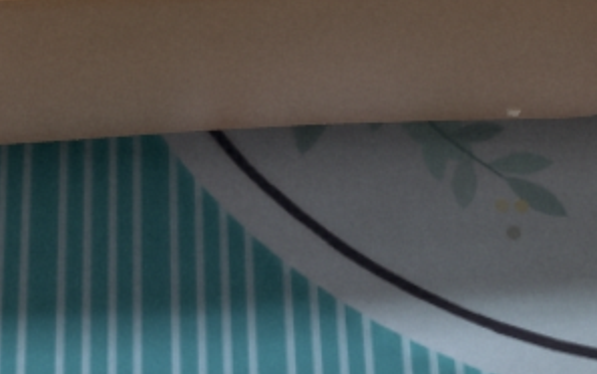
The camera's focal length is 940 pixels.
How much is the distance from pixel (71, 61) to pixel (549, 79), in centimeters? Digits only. 6.6
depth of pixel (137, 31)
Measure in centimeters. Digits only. 11.0
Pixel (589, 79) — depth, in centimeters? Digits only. 13.4
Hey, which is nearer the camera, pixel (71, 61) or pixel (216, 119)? pixel (71, 61)
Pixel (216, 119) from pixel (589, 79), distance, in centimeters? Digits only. 5.5
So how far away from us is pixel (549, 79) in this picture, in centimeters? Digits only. 13.3
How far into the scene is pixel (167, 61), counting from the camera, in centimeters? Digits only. 12.0
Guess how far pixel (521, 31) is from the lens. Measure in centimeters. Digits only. 11.7
